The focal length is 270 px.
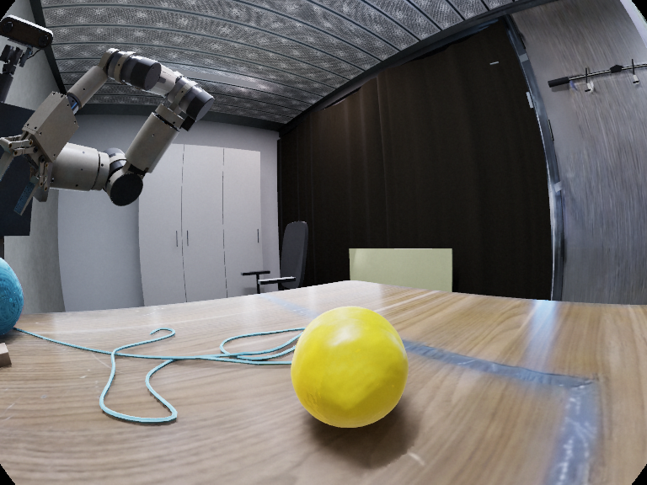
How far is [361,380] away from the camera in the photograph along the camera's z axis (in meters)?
0.09

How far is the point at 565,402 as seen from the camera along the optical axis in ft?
0.28

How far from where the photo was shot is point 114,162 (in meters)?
0.56

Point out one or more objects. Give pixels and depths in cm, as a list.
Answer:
- loose yarn [129,418]: 9.4 cm
- yellow lemon [364,352]: 9.7 cm

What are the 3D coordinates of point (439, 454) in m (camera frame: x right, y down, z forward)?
(0.049, 0.089, 0.081)

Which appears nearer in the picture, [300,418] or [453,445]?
[453,445]

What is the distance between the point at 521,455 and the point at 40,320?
48.2cm

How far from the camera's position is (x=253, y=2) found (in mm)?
1145

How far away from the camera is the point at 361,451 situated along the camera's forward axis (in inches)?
3.59

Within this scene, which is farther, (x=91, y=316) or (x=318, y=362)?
(x=91, y=316)

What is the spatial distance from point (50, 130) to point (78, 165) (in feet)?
0.90

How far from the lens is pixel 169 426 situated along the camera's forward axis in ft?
0.33

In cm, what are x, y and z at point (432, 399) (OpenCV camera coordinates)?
(6.1, 8.8, 12.5)

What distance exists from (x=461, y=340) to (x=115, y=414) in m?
0.26

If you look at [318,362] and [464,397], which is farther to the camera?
[464,397]

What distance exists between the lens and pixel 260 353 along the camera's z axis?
0.20 m

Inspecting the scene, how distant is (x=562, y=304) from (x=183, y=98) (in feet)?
2.76

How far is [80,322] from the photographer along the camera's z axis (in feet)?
0.77
